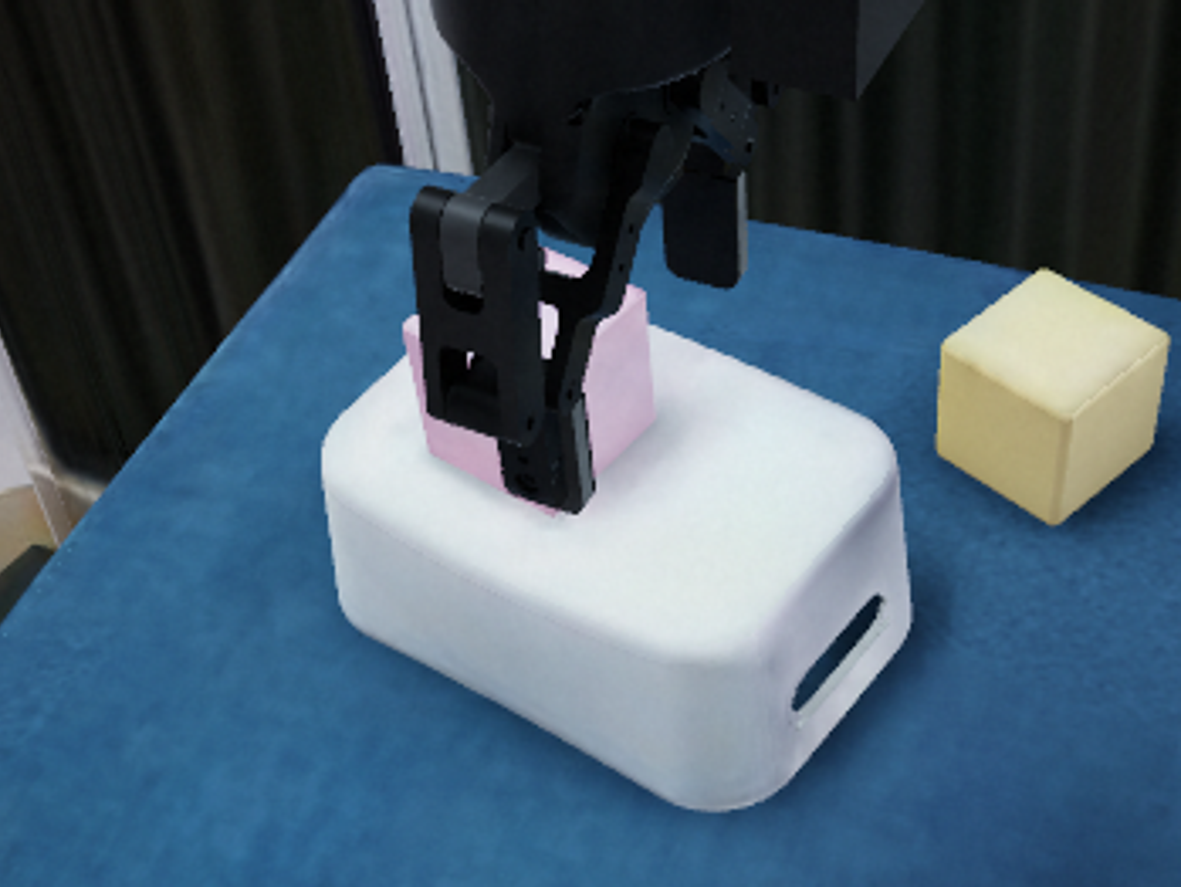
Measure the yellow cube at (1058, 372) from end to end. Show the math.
Actual span ~ 9.7 cm
Edges: (994, 490), (1099, 298)
Apparent span = sqrt((1099 - 994)**2 + (490 - 298)**2) = 219 px
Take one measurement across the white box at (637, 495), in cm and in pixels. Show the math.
Actual span ~ 17.6 cm
Edges: (517, 714), (717, 352)
Apparent span = sqrt((717 - 517)**2 + (714 - 352)**2) = 414 px
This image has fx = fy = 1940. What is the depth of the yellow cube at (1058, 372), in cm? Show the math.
Distance = focal length * actual span / apparent span = 1940 * 9.7 / 219 = 85.9 cm
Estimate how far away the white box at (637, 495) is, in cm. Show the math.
Distance = focal length * actual span / apparent span = 1940 * 17.6 / 414 = 82.5 cm
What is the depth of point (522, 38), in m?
0.397
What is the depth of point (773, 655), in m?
0.748
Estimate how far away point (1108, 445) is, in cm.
85.8
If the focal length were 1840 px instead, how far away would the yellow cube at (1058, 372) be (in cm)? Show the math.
Distance = focal length * actual span / apparent span = 1840 * 9.7 / 219 = 81.5 cm
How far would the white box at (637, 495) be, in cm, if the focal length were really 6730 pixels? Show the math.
Distance = focal length * actual span / apparent span = 6730 * 17.6 / 414 = 286.1 cm
